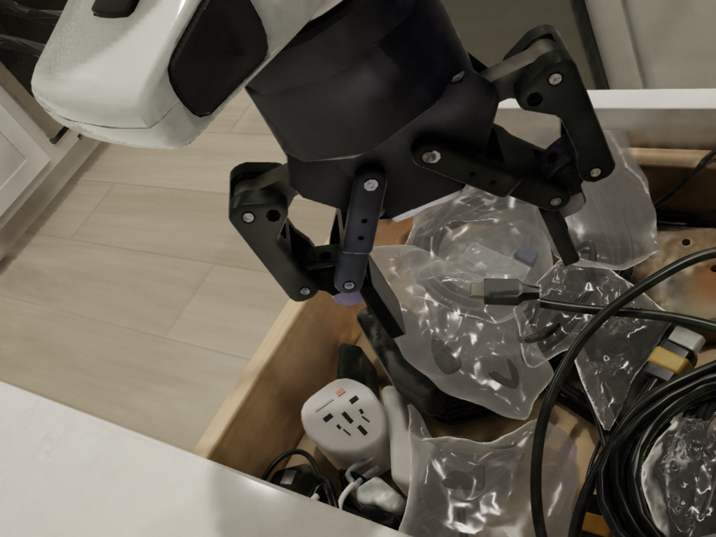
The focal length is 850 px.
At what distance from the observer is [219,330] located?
196.6 centimetres

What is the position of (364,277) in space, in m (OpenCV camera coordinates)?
(0.003, 0.004, 0.364)

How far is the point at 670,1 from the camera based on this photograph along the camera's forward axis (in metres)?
1.268

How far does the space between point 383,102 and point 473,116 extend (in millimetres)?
49

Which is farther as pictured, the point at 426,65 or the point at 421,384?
the point at 421,384

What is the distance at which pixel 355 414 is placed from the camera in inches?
22.92

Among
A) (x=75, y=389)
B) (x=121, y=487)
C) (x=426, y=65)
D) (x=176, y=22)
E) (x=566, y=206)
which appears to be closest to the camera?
(x=176, y=22)

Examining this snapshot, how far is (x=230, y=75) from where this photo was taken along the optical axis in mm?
227

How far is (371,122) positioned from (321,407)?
349 millimetres

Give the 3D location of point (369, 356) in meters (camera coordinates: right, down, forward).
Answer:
(0.009, 0.069, 0.665)

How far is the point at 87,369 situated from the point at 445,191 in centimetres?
190.5

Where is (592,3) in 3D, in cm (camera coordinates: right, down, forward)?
(36.6, -41.3, 132.7)

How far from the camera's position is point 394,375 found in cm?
57.8

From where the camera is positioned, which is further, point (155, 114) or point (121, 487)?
point (121, 487)

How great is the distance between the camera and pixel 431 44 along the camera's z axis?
27.6 centimetres

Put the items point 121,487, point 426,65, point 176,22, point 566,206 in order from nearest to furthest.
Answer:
point 176,22 < point 426,65 < point 566,206 < point 121,487

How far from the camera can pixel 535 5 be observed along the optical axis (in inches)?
53.13

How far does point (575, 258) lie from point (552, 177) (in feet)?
0.150

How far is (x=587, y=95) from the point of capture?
0.996ft

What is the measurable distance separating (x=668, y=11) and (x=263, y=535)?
115.9 centimetres

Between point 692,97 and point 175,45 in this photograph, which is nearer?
point 175,45

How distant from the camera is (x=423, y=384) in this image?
22.35 inches

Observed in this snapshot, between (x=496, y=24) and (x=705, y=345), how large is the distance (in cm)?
98.5
